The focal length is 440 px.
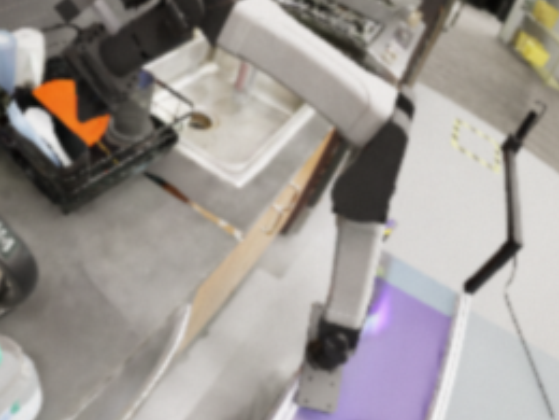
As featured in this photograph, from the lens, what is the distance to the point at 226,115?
3.901ft

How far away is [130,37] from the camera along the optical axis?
17.19 inches

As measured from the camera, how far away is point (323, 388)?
26.50 inches

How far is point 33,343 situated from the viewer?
50.5cm

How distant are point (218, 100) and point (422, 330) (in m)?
0.824

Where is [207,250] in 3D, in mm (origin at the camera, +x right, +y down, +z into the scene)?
(-117, 68, 713)

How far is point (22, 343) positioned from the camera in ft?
1.633

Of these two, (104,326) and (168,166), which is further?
(168,166)

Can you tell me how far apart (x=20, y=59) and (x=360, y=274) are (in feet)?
2.326

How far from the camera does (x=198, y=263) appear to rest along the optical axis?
0.691m

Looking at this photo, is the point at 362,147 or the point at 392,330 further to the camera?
the point at 392,330

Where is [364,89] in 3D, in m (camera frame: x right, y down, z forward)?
(0.083, -0.109, 0.396)

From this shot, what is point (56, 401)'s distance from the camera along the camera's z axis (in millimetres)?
471

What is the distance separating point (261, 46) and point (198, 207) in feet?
1.356

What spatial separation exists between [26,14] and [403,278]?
98.7cm

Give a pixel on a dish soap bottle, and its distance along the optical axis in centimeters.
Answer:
(5, 397), 32.8 centimeters

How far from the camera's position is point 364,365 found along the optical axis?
76.4 cm

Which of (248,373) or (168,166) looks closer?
(168,166)
